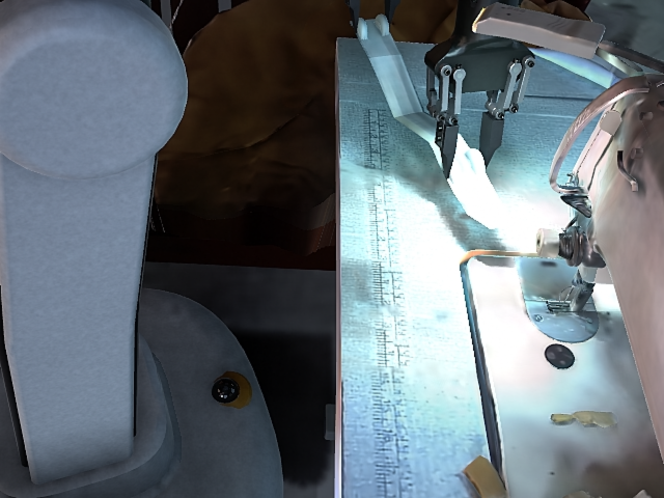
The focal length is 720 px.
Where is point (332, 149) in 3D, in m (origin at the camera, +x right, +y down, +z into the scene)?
(0.001, -0.138, 1.007)

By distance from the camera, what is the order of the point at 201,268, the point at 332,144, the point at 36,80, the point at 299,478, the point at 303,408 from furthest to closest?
1. the point at 201,268
2. the point at 303,408
3. the point at 299,478
4. the point at 332,144
5. the point at 36,80

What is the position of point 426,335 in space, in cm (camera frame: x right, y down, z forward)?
(8.0, 7.3, 60.8)

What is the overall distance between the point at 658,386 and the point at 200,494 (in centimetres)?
70.0

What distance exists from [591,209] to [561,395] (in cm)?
16.0

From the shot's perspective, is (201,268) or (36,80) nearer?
(36,80)

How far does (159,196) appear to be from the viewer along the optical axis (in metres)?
1.07

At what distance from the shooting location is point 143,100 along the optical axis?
493 millimetres

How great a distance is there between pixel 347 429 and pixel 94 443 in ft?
1.41

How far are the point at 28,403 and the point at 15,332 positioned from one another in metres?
0.12

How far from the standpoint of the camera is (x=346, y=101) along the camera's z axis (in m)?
0.82

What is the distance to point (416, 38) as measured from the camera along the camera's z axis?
47.52 inches

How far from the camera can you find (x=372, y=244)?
2.211ft

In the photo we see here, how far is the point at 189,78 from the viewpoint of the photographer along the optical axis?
3.776ft

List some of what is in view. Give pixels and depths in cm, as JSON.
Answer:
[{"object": "pale yellow scrap", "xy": [597, 416], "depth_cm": 56.5}, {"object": "pale strip", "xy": [377, 46], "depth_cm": 82.6}, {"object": "small tan fabric scrap", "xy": [479, 469], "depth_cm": 52.5}]

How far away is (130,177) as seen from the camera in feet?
1.90

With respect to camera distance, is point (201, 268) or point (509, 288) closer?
point (509, 288)

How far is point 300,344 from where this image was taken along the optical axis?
1445 mm
